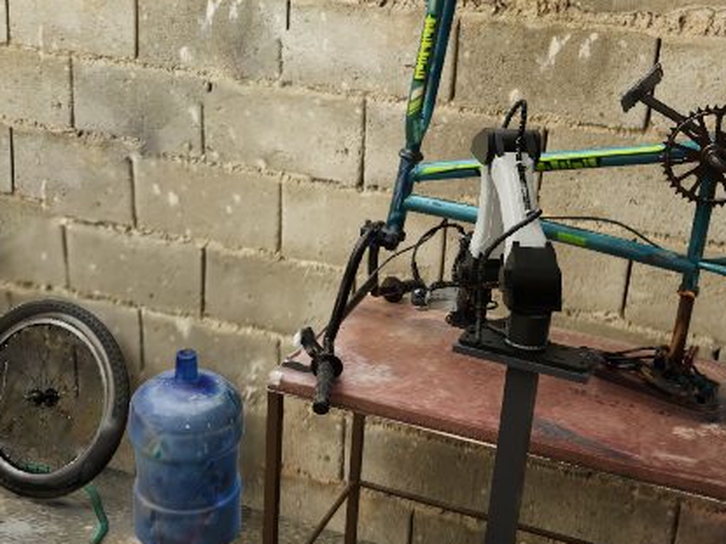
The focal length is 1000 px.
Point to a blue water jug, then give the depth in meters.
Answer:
(174, 478), 2.435 meters

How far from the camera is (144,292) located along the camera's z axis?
104.78 inches

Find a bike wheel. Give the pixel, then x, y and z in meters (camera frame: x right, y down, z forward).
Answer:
(30,315), at (-0.920, 0.121, 2.753)

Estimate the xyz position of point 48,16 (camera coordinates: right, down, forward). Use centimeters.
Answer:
(-80.8, -65.5, 255.1)

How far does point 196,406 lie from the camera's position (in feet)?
7.887

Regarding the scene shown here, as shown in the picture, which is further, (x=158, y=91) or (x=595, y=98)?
(x=158, y=91)

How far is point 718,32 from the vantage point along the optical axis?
76.39 inches

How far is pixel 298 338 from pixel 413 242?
58.8cm

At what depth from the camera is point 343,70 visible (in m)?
2.263

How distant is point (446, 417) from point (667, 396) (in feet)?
1.332

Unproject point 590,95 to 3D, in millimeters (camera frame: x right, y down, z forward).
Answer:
(471, -366, 2067)

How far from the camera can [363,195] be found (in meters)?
2.339

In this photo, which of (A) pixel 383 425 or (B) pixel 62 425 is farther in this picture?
(B) pixel 62 425

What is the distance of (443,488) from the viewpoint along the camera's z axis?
8.161 feet

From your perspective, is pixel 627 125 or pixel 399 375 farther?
pixel 627 125

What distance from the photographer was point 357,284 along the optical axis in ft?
7.900

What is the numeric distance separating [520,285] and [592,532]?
1112 mm

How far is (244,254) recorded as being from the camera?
2508 millimetres

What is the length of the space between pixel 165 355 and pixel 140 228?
0.356 metres
